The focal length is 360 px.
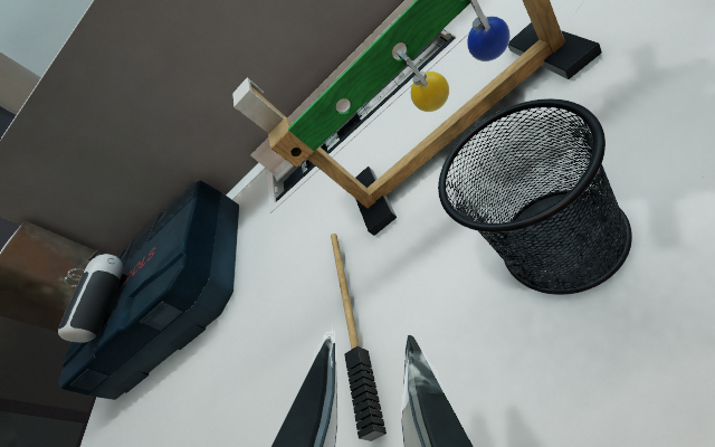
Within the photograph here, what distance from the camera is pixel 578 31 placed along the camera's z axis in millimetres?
359

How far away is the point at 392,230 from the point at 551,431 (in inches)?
8.81

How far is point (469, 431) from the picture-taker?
242mm

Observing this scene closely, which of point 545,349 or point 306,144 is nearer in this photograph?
point 545,349

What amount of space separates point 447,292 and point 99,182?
65.9cm

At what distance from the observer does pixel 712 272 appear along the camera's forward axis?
0.665ft

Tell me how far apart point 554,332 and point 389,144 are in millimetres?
308

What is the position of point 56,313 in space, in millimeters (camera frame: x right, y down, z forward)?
(-516, 154, 621)

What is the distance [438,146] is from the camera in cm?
38.7

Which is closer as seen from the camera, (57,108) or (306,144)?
(306,144)

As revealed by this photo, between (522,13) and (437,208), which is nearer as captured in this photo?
(437,208)

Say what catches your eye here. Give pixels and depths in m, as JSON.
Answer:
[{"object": "dark blue box", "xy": [142, 331], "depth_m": 0.529}, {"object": "yellow bauble", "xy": [422, 95], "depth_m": 0.308}, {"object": "black basket", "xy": [540, 217], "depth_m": 0.178}, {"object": "pole", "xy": [358, 379], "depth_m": 0.302}, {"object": "trestle", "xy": [545, 44], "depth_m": 0.344}, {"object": "rounded cylinder", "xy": [87, 291], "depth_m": 0.565}]

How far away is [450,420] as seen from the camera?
0.09m

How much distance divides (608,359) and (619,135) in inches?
6.65

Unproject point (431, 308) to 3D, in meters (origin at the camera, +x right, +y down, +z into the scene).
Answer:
(0.063, 0.073, 0.309)

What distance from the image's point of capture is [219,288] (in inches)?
21.00

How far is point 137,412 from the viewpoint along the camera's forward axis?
55.8 cm

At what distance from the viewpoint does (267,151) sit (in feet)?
2.14
